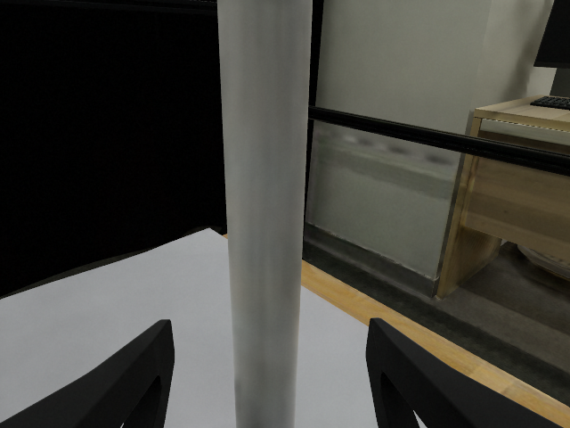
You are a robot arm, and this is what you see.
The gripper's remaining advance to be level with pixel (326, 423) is 0.175 m.
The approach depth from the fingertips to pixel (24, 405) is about 0.203 m.
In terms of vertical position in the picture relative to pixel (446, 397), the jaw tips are further up.
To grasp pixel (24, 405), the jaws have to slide left.
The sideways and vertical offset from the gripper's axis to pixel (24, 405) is 0.242 m to the left and 0.256 m down.
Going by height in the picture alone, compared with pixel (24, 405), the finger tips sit higher.
